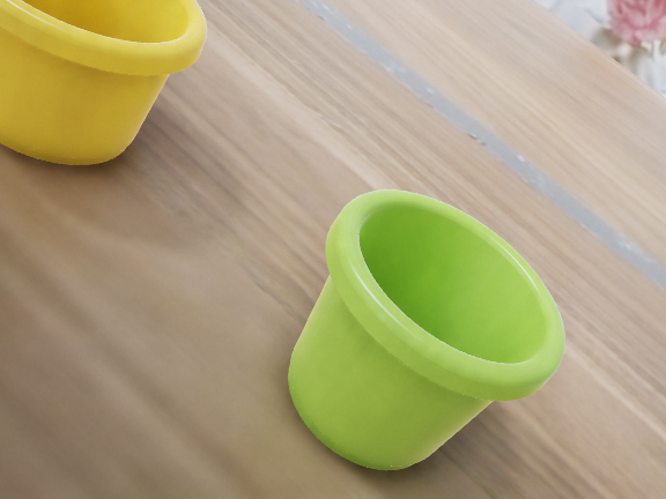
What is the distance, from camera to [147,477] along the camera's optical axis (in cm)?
12.8

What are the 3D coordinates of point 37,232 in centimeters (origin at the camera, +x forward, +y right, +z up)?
(15.7, -5.8, 0.3)

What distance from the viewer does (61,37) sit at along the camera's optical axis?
148mm

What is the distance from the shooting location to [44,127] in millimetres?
166

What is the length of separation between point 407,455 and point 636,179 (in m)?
0.243

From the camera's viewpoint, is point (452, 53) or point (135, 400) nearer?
point (135, 400)

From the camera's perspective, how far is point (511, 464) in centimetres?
17.0

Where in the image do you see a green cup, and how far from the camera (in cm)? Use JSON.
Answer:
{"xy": [378, 356], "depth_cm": 13.2}

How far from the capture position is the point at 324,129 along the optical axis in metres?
0.244

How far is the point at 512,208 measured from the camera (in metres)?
0.265

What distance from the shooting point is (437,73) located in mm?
327

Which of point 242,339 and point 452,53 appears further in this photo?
point 452,53

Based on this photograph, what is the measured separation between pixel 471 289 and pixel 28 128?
98 millimetres

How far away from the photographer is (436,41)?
0.357m

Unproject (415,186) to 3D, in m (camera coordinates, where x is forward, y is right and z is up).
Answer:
(0.244, 0.026, 0.020)

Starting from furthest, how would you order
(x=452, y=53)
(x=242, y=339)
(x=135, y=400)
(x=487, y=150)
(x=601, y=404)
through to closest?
(x=452, y=53)
(x=487, y=150)
(x=601, y=404)
(x=242, y=339)
(x=135, y=400)

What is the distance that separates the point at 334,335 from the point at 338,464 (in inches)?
1.05

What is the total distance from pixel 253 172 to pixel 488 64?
0.648 ft
